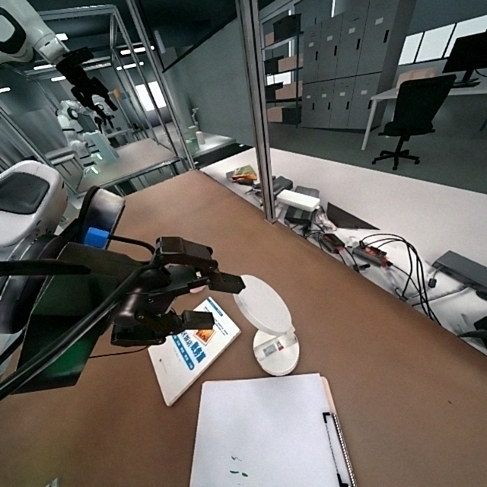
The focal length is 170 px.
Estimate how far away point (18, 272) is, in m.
0.060
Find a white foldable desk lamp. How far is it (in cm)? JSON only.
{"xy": [274, 332], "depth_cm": 25.3}
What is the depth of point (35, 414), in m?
0.476
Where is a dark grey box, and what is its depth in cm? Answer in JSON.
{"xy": [472, 275], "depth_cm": 50.3}
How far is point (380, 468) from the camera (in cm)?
31.4
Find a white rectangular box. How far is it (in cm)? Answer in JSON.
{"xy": [303, 199], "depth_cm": 86.5}
